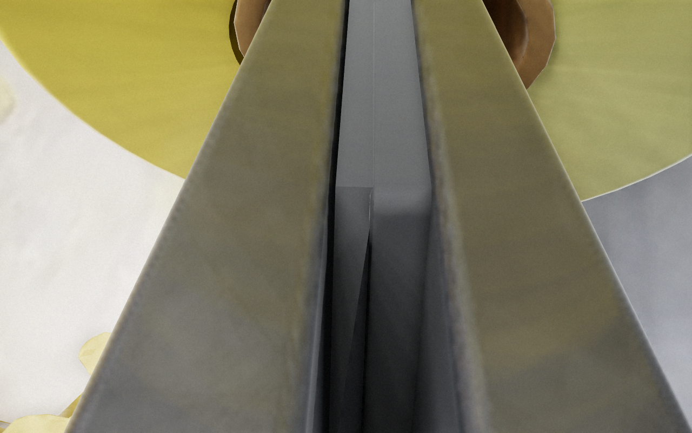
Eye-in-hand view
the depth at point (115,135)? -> Approx. 4.9 inches.
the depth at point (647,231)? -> Approx. 9.1 inches.
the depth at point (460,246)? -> Approx. 1.4 inches.
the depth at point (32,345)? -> Approx. 8.7 inches.
